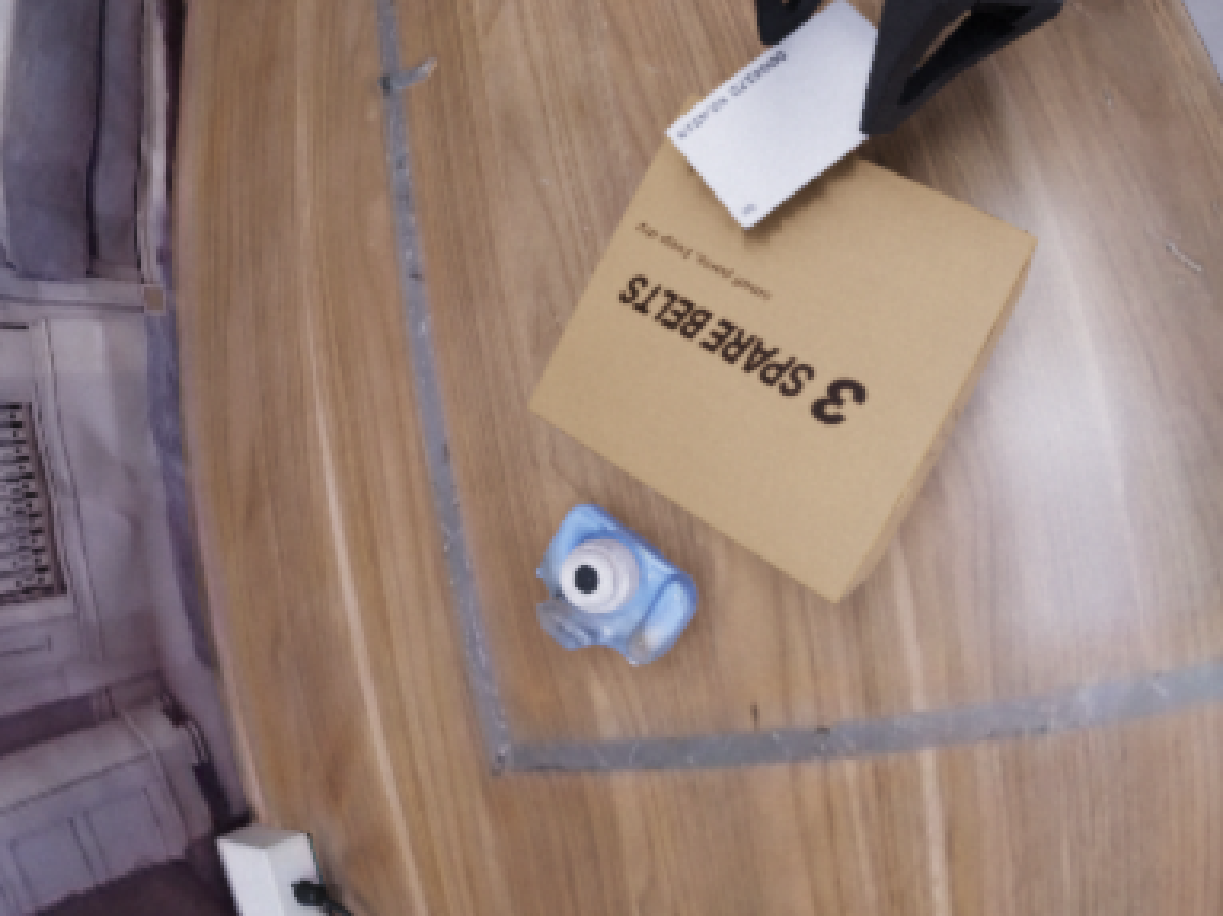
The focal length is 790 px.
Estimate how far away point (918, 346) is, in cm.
26.3
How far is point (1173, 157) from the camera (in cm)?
29.1
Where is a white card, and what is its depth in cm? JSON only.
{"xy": [764, 138], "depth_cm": 26.5}
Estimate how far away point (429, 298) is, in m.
0.464
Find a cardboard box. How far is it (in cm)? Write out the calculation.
Pixel: (771, 400)
Opposite edges: (692, 513), (868, 161)
Apparent size = √((868 − 692)² + (513 − 161)²) = 394 px
Physical size ≈ 14.9 cm
Distance = focal length × physical size / apparent size = 790 × 14.9 / 394 = 29.9 cm
